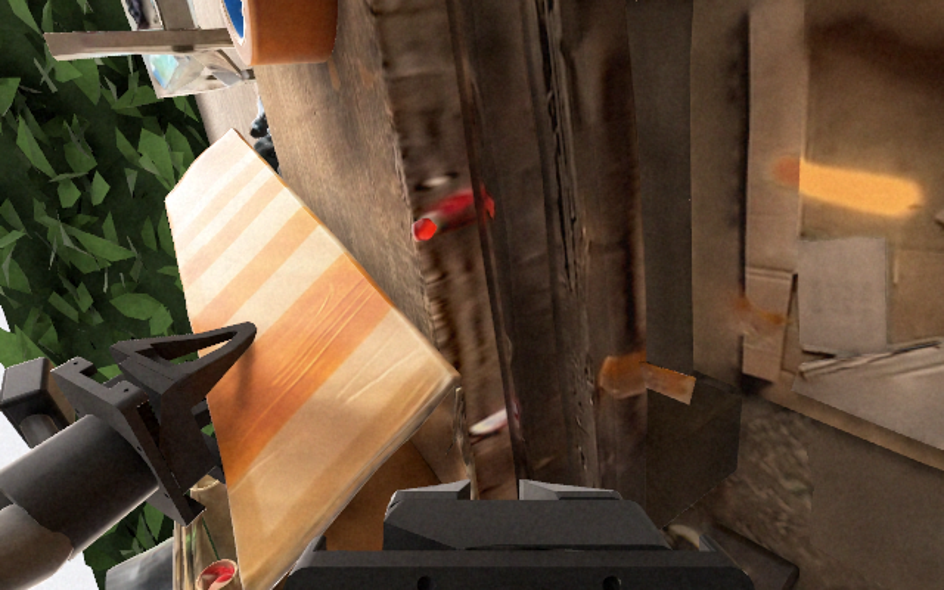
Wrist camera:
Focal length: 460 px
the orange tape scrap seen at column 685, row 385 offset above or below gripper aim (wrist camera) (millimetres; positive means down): -26
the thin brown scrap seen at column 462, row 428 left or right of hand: left
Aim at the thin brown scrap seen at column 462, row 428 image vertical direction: up
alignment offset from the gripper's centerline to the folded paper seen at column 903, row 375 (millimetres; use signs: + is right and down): (269, -31)
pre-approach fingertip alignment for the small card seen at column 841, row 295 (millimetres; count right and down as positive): (248, -82)
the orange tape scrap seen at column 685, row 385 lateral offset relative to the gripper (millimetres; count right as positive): 125
